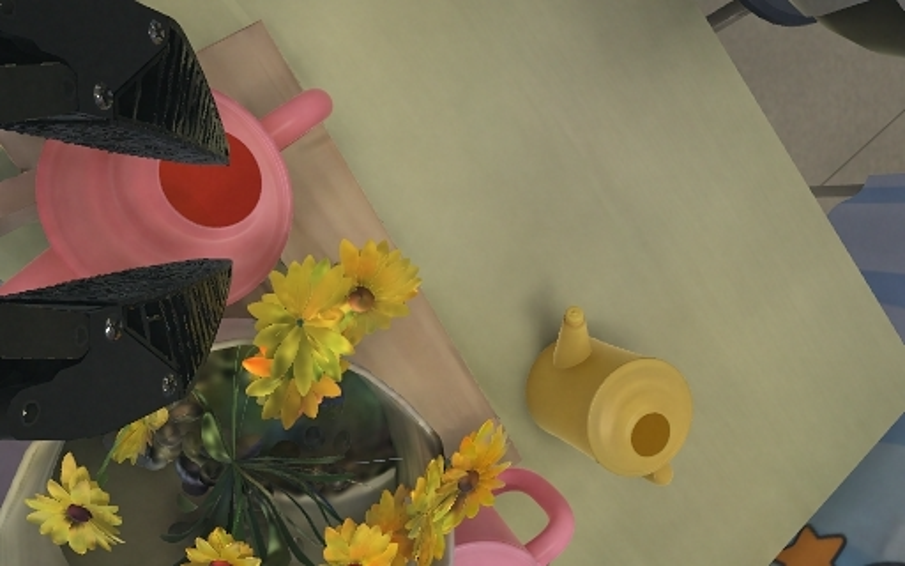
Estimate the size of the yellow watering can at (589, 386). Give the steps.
True span ≈ 14.2 cm
Endpoints: (539, 355), (681, 443)
Span in pixels = √((681 − 539)² + (443 − 355)²) = 167 px
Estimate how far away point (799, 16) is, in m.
1.015
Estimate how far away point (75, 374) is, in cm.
11.6
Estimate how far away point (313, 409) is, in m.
0.239
